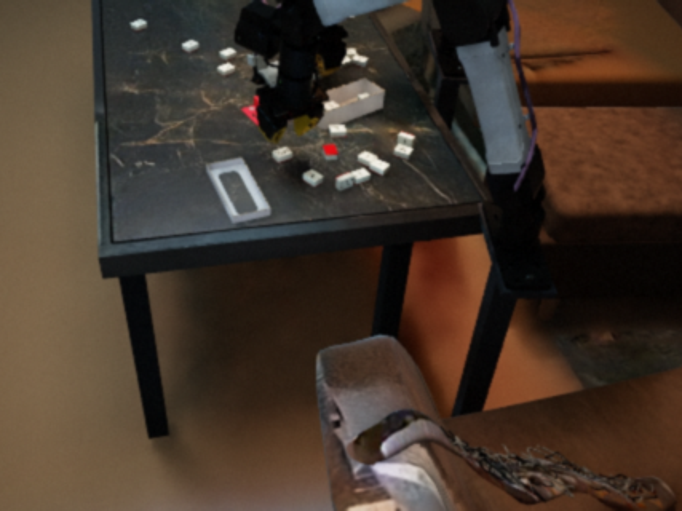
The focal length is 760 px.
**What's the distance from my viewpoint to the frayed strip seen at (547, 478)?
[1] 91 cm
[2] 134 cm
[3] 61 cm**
1

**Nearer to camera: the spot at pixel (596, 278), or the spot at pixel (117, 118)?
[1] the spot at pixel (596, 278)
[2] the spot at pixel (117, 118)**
2

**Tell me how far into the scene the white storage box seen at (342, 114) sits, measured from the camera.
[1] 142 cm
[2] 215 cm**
1

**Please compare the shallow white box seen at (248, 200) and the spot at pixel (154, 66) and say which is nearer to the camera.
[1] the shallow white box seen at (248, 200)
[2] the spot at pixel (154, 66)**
1

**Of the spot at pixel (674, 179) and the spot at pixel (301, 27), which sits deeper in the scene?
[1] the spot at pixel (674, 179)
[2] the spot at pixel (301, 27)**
1

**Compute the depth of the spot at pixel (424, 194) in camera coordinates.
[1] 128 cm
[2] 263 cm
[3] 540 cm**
1

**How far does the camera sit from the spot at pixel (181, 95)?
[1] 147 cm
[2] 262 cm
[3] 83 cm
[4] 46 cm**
1

